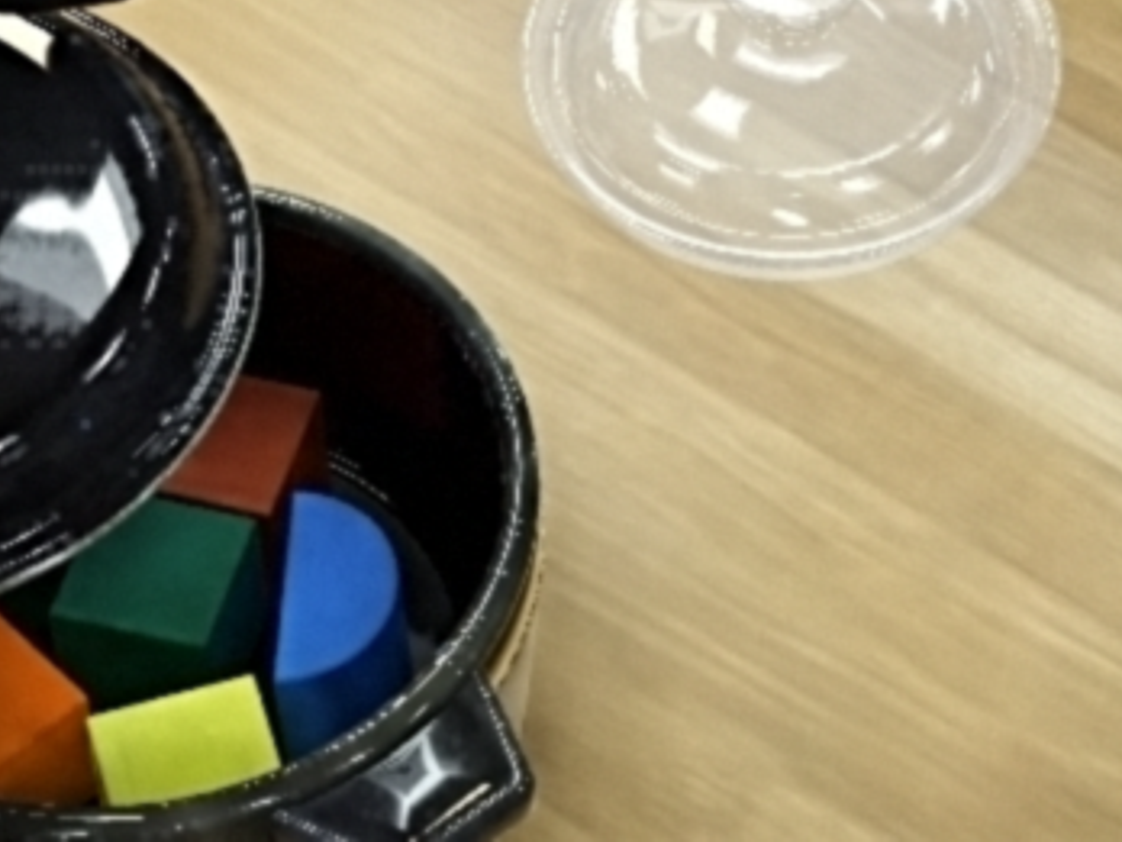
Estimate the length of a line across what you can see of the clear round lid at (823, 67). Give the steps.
Real span ~ 9.3 cm
Endpoints: (519, 67), (1060, 67)
Span in the image = 1060 - 519 = 541 px
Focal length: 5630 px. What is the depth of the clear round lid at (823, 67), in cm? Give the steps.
Depth = focal length * real span / span in the image = 5630 * 9.3 / 541 = 96.8 cm
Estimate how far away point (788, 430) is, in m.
0.931
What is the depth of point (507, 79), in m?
0.979
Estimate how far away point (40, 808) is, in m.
0.810
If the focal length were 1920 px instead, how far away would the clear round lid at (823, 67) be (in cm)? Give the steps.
Depth = focal length * real span / span in the image = 1920 * 9.3 / 541 = 33.0 cm
